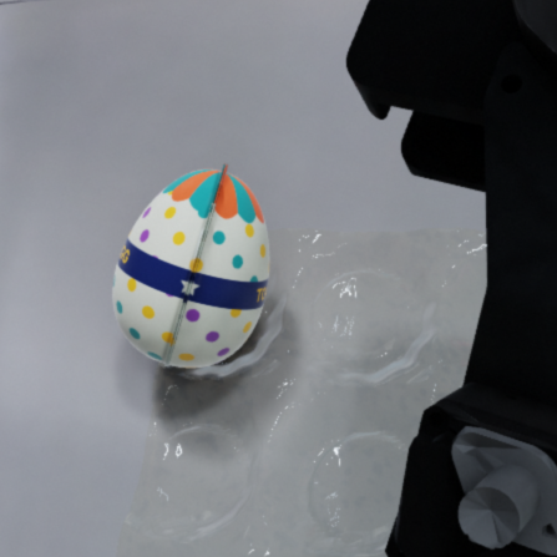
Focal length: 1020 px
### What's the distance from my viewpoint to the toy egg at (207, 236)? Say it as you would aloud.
Three hundred fourteen millimetres

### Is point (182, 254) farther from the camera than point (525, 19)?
Yes

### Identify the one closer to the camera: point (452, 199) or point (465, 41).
Point (465, 41)

